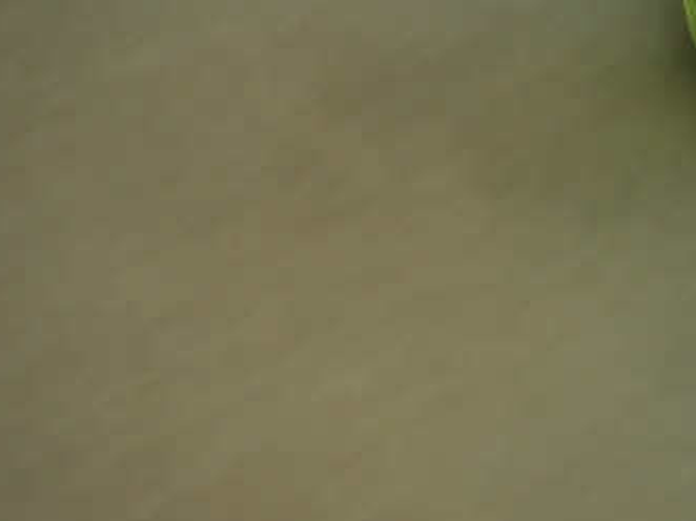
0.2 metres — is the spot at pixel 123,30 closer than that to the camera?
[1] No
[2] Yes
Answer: 1
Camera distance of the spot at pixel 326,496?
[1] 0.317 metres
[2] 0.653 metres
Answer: 1
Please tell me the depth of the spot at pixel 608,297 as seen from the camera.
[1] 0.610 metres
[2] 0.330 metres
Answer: 2
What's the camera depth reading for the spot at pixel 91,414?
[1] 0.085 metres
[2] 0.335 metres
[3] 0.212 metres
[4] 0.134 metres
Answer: 2
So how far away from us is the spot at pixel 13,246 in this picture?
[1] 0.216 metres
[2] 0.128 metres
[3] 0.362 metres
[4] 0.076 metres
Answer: 3
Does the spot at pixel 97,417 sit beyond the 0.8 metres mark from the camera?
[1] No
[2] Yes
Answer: 1
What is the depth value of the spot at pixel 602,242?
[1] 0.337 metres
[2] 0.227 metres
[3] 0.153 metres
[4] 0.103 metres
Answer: 1
